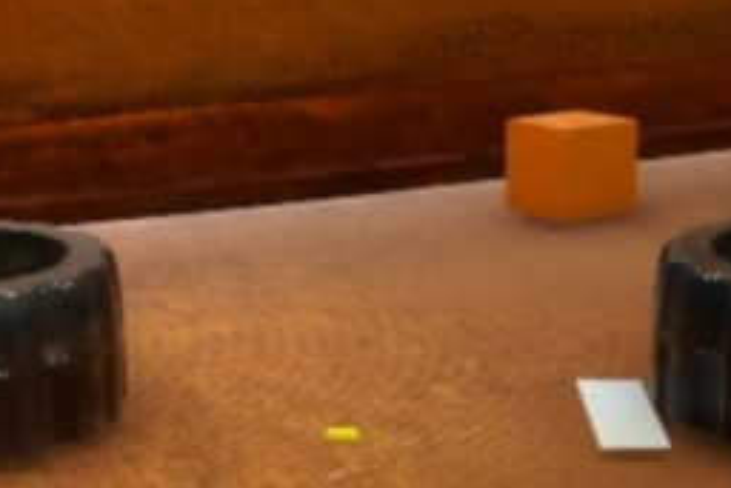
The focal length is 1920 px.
To pick up the small orange block at pixel (595, 161), how wide is it across in millimeters?
Close to 35 millimeters.
Tell me the distance between the camera and the small orange block at pixel (595, 161). I need it in millimeters.
It's roughly 514 millimeters from the lens.
